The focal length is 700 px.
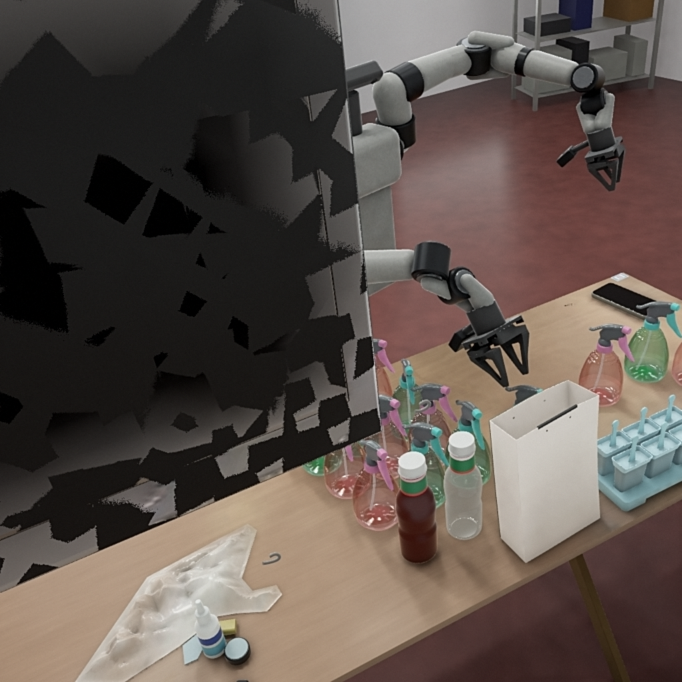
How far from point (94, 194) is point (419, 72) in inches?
48.67

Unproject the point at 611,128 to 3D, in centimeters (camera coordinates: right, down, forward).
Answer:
(62.2, -48.9, 160.6)

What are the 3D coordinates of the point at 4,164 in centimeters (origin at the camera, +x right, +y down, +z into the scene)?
(-24.2, -12.7, 50.2)

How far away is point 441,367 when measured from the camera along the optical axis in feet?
5.311

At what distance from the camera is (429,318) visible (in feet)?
10.457

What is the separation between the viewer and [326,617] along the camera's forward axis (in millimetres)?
1108

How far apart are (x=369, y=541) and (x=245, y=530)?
9.02 inches

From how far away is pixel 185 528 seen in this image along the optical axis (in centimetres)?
130.0

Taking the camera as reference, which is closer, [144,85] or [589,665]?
[144,85]

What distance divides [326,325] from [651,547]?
68.23 inches

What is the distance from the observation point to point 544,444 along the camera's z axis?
1.080 meters

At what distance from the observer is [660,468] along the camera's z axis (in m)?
1.238

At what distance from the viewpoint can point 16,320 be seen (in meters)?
0.565

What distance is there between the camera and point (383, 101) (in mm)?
1597

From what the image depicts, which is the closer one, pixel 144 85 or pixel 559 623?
pixel 144 85

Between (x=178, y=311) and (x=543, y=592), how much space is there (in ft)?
5.500

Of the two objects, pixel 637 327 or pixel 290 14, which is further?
pixel 637 327
